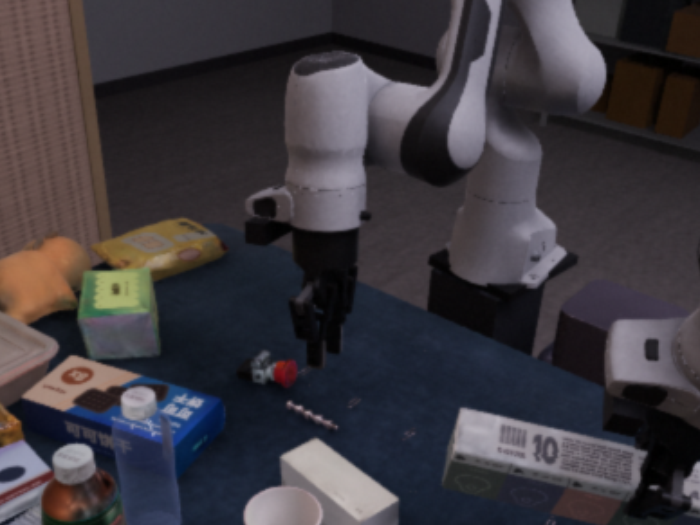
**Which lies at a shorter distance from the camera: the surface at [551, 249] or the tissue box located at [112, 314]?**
tissue box located at [112, 314]

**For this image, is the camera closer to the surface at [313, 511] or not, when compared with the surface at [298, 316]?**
yes

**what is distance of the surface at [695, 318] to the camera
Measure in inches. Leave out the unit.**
23.6

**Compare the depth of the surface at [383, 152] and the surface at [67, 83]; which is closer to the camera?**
surface at [383, 152]

